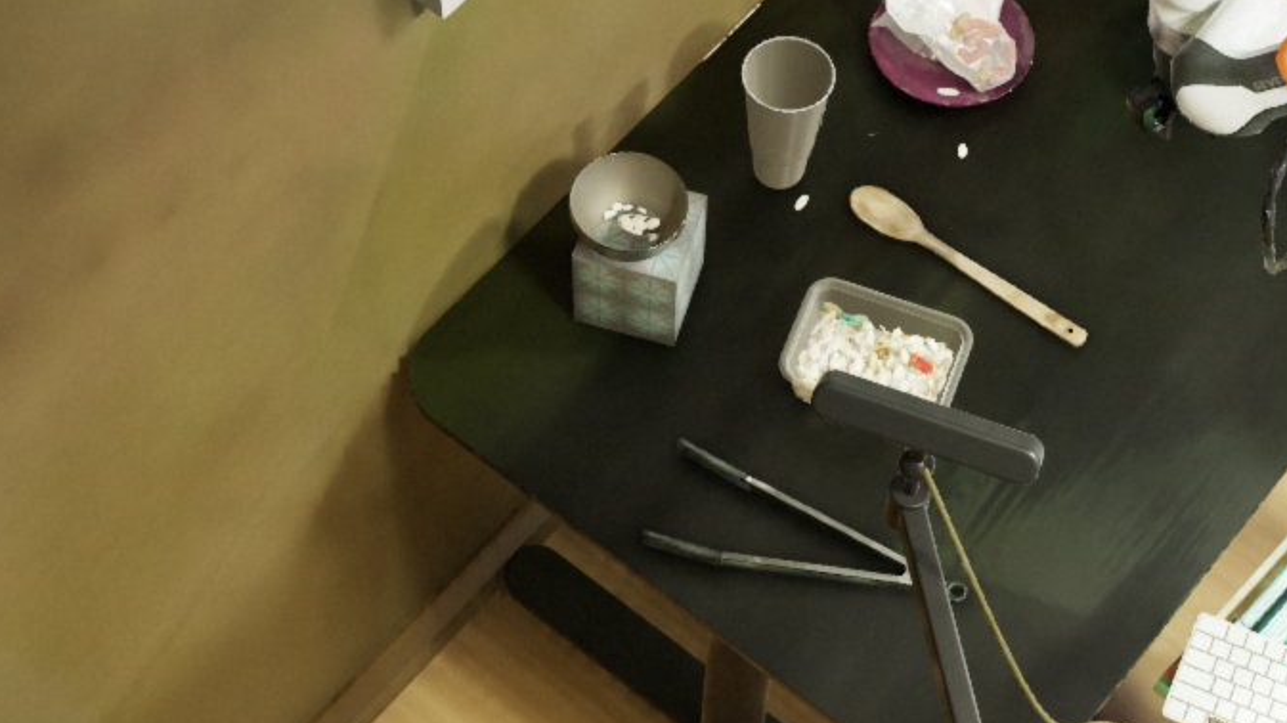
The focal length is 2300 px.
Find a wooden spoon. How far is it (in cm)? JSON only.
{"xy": [901, 217], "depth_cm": 253.5}
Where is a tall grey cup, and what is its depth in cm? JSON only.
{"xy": [798, 104], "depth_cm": 252.0}
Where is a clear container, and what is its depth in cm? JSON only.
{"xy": [934, 326], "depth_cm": 241.3}
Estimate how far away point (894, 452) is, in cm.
240.5
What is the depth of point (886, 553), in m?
2.326
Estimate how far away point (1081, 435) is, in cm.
241.5
